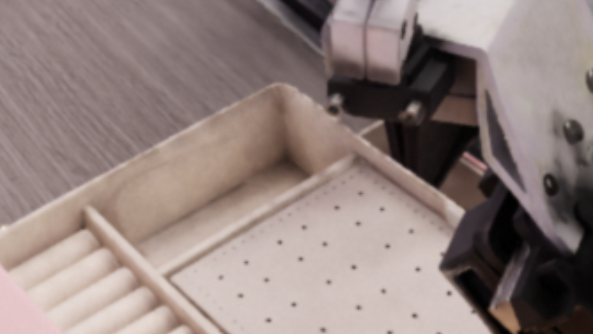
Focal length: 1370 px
What's the depth to the spot at pixel (312, 36)? -> 29.7 inches
Taking 31 inches as the threshold, is the spot at pixel (252, 313) beyond it from the camera? -> no
Depth to the spot at pixel (562, 278), please. -> 12.0 inches
So how far away from us is the spot at pixel (57, 82) in this picture? -> 29.1 inches
What's the camera's distance to the spot at pixel (27, 68)? -> 29.5 inches
what is distance of the spot at pixel (549, 46) to the camera -> 12.7 inches
Give the depth of the spot at pixel (438, 36) relative to the camera. -> 12.0 inches
Judging from the image, how far is the spot at pixel (27, 68) from the spot at pixel (438, 36)? -> 18.9 inches
